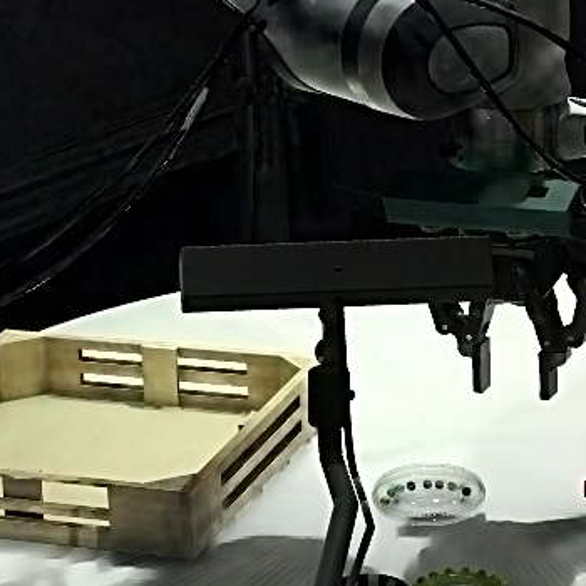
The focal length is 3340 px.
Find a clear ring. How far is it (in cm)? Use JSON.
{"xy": [407, 509], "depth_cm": 243.9}
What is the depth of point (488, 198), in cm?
230.6
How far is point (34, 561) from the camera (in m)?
2.43
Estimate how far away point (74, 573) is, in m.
2.40
